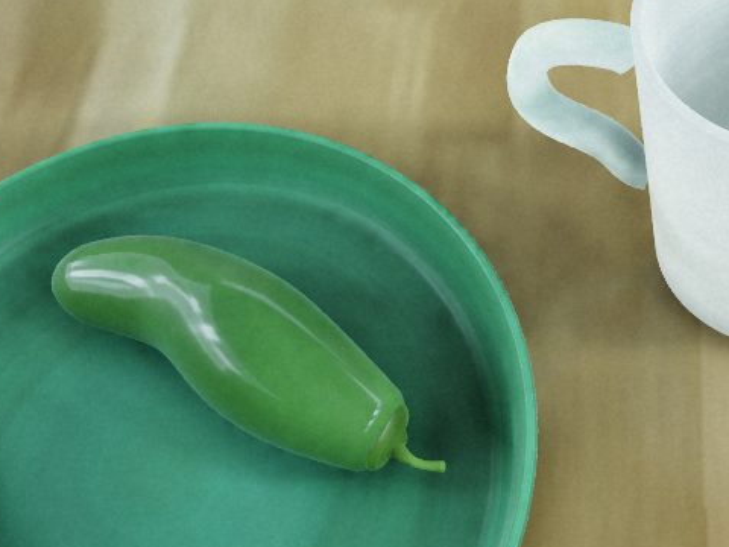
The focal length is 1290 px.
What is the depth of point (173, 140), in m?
0.352
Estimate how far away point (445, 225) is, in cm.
31.9
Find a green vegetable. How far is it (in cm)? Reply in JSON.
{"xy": [255, 374], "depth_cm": 28.9}
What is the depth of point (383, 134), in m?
0.366
